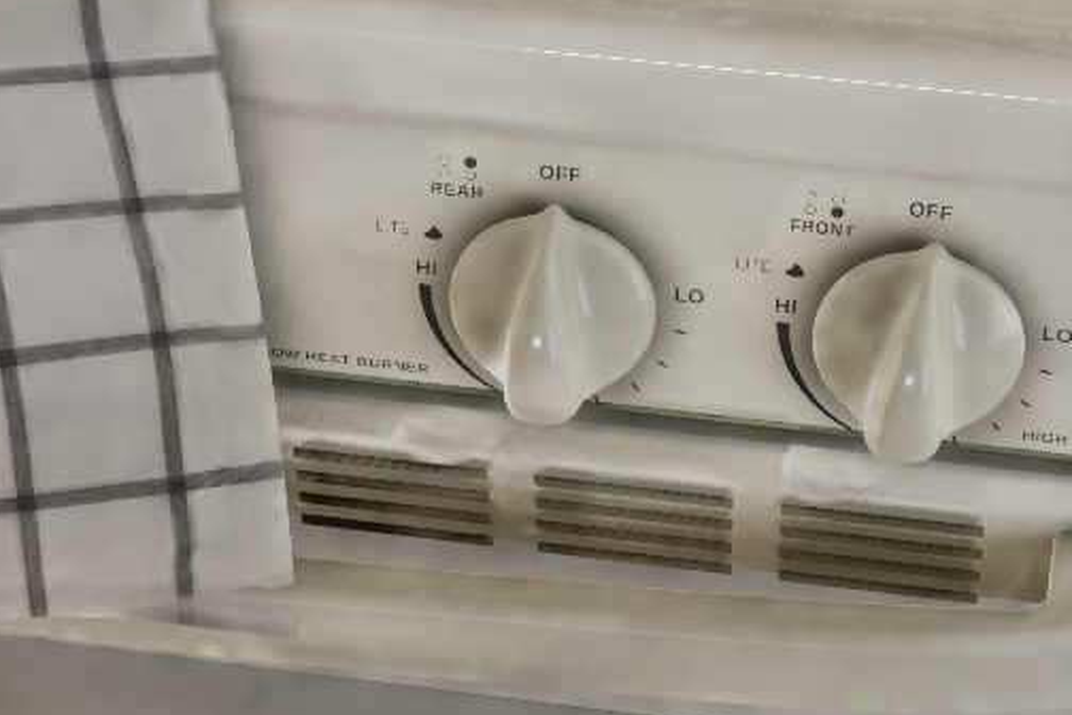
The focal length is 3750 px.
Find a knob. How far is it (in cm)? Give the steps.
Pixel: (917, 324)
Edges: (838, 399), (1001, 288)
Size in the image = √((1001 - 838)² + (399 - 288)²) = 197 px
Real size ≈ 5.0 cm
Depth = focal length × real size / size in the image = 3750 × 5.0 / 197 = 95.2 cm
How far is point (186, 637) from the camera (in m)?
0.954
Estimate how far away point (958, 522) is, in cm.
94.0
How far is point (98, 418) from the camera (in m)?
0.939
